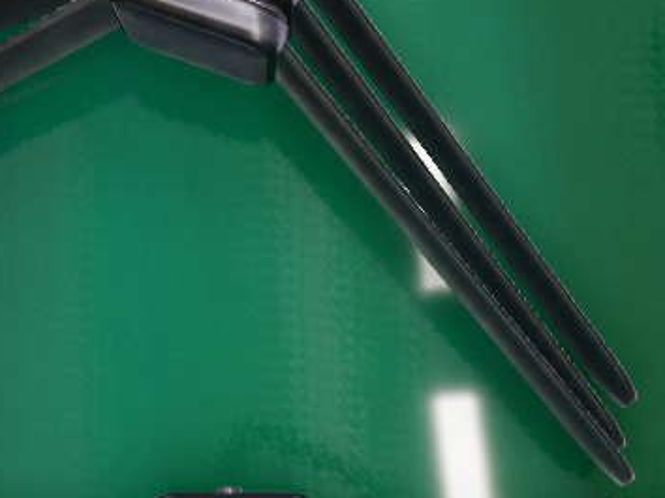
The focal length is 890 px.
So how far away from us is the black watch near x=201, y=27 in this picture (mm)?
~189 mm.
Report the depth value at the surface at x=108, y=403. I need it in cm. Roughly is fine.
~21 cm.
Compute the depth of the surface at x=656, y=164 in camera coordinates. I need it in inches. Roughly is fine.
~9 in.
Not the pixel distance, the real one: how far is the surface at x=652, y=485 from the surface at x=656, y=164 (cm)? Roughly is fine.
~8 cm.
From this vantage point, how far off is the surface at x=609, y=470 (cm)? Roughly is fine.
~20 cm.
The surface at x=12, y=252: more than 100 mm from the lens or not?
Yes.
